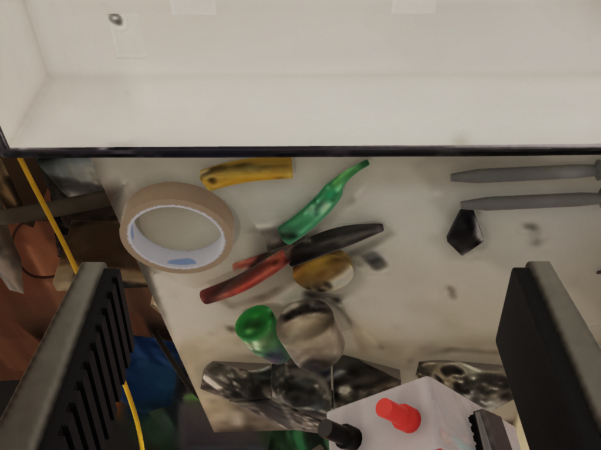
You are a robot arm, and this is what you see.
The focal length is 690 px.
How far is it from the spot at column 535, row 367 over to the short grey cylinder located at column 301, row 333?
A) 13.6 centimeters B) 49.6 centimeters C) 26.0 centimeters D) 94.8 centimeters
B)
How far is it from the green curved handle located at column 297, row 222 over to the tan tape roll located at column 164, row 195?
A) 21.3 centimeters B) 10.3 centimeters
B)
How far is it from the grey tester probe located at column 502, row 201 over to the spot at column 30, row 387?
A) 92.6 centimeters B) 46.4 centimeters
B)
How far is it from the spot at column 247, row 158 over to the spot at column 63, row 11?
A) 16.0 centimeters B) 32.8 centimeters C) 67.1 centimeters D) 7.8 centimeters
A)
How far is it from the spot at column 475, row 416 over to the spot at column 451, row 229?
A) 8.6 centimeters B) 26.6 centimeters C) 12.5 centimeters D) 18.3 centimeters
B)
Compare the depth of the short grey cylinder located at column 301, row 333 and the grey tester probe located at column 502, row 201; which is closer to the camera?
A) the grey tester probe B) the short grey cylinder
A)
